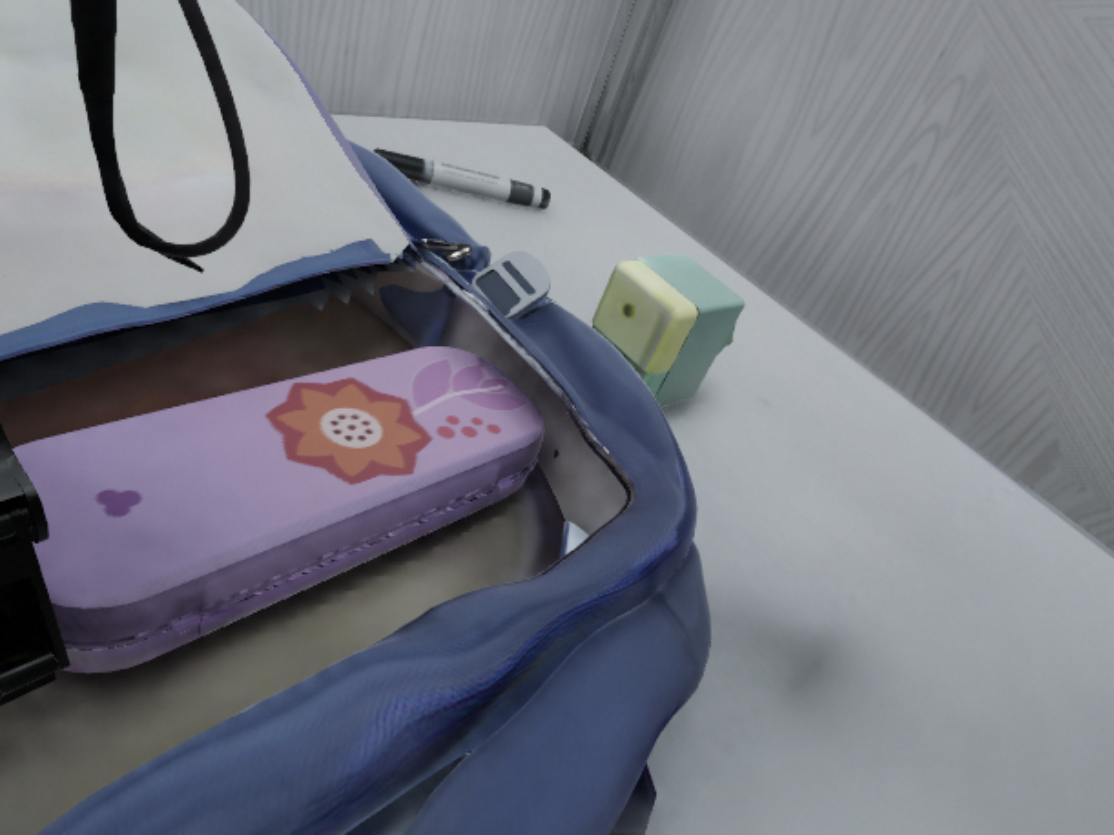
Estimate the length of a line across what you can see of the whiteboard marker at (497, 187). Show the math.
Real size ≈ 9.7 cm
Opposite edges: (433, 173), (550, 200)
Apparent size = sqrt((550 - 433)^2 + (200 - 173)^2) = 120 px
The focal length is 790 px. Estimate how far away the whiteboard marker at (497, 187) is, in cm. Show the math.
Depth = focal length * real size / apparent size = 790 * 9.7 / 120 = 63.9 cm
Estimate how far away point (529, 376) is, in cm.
39.3
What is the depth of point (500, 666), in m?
0.195
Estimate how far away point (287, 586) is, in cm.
27.7
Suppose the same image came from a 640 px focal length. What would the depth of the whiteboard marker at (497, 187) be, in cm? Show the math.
Depth = focal length * real size / apparent size = 640 * 9.7 / 120 = 51.7 cm
